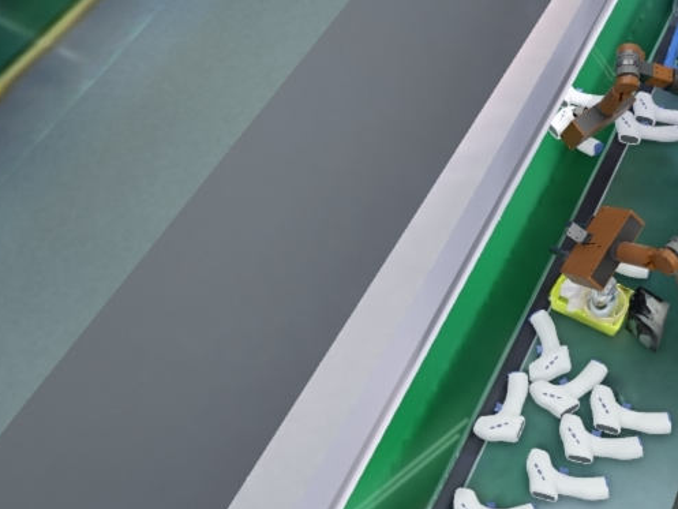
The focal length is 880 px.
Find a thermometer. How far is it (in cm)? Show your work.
Pixel: (585, 452)
Edge pixels: (559, 433), (636, 458)
Apparent size = sqrt((636 - 559)^2 + (458 - 433)^2) = 81 px
True size: about 14.6 cm
Distance from the camera = focal length * true size / apparent size = 880 * 14.6 / 81 = 158.6 cm
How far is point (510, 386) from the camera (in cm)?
177.1
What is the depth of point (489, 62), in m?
1.616
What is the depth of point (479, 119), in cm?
165.2
